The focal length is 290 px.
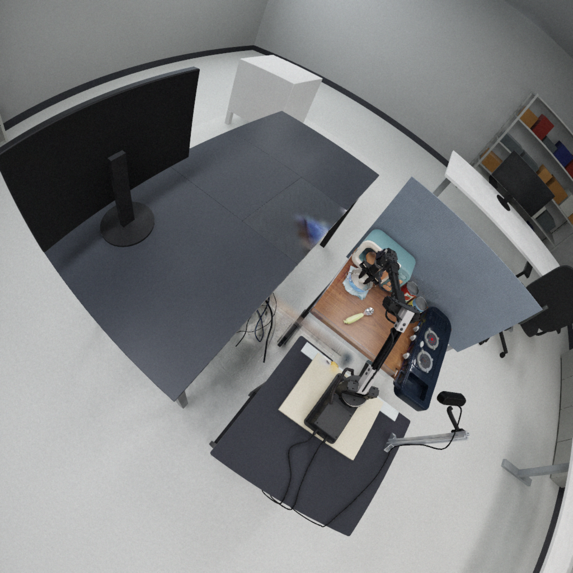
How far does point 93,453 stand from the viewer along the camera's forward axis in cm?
102.9

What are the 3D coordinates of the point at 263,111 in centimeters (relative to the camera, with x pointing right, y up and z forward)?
(-19.9, 154.3, 220.4)

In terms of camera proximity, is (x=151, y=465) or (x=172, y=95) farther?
(x=151, y=465)

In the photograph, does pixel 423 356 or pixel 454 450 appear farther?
pixel 454 450

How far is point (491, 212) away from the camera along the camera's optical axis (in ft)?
6.229

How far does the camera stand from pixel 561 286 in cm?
141.7

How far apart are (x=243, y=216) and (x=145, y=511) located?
4.765 ft

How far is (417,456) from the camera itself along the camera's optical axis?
152.1 centimetres

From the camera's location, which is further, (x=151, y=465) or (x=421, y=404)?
(x=151, y=465)

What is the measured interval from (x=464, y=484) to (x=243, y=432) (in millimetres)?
1929

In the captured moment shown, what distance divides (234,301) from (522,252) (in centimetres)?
239.1

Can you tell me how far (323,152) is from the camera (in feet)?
4.692

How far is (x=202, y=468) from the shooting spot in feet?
3.880

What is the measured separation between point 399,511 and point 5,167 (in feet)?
7.511

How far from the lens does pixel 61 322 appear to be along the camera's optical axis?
1.263 m

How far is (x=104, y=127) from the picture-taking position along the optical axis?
1.755 ft

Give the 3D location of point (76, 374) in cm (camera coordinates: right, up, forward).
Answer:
(-110.0, -46.2, 117.8)
